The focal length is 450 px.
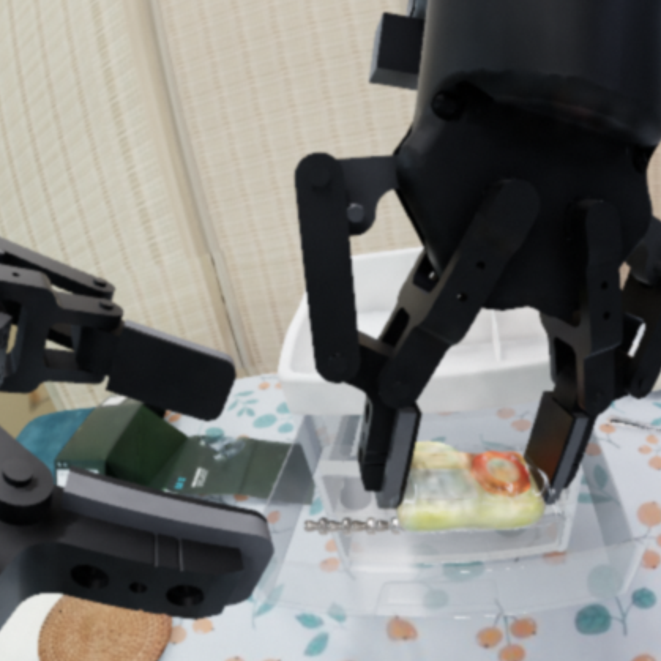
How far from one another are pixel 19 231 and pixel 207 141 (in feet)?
2.008

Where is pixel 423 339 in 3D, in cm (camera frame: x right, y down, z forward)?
(2.4, 0.3, 11.7)

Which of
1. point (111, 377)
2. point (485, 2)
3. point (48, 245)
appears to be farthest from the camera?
point (48, 245)

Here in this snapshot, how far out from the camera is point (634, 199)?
109 millimetres

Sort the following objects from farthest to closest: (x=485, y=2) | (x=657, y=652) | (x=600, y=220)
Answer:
(x=657, y=652)
(x=600, y=220)
(x=485, y=2)

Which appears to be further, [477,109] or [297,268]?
[297,268]

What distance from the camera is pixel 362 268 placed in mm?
412

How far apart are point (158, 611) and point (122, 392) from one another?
79mm

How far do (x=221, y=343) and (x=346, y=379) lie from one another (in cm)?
81.7

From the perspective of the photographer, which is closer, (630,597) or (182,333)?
(630,597)

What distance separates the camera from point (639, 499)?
1.179 feet

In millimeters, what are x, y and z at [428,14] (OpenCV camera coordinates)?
(27, -88, 103)

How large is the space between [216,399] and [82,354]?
44mm

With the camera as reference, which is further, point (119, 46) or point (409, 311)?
point (119, 46)

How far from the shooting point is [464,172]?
0.106 meters

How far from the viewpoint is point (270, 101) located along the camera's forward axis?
0.674 m

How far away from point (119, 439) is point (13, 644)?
0.951 feet

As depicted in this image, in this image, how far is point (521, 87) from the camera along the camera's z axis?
0.274 ft

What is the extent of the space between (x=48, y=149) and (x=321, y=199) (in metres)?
1.003

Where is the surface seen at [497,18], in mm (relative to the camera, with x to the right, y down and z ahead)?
(37, -71, 80)

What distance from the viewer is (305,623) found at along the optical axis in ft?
1.128

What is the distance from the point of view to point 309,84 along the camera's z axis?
652 mm

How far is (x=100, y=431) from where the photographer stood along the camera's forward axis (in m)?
0.530
